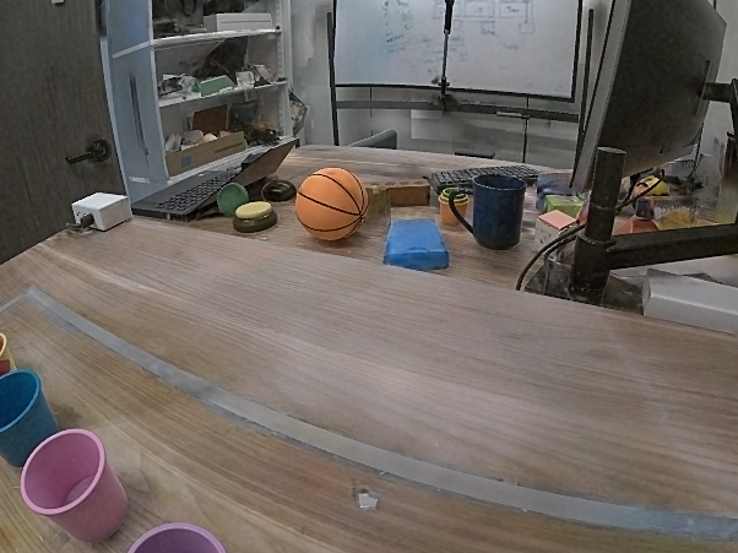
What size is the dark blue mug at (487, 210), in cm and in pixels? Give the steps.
True span ≈ 11.5 cm
Edge pixels: (450, 206), (523, 215)
Span in the image = √((523 − 450)² + (215 − 206)²) = 74 px
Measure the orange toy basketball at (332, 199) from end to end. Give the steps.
True span ≈ 11.2 cm
Edge pixels: (332, 168), (332, 240)
Span in the image = 240 − 168 = 72 px
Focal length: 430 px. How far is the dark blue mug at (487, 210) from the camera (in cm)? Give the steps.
Depth = focal length × true span ÷ span in the image = 430 × 11.5 ÷ 74 = 66.8 cm
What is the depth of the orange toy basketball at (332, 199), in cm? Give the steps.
Depth = focal length × true span ÷ span in the image = 430 × 11.2 ÷ 72 = 66.9 cm
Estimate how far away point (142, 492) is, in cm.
23.8
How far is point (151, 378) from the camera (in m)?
0.341
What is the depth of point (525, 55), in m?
1.700
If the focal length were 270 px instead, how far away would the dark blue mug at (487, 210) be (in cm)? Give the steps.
Depth = focal length × true span ÷ span in the image = 270 × 11.5 ÷ 74 = 42.0 cm
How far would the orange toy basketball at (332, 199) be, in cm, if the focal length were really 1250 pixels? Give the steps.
Depth = focal length × true span ÷ span in the image = 1250 × 11.2 ÷ 72 = 194.4 cm
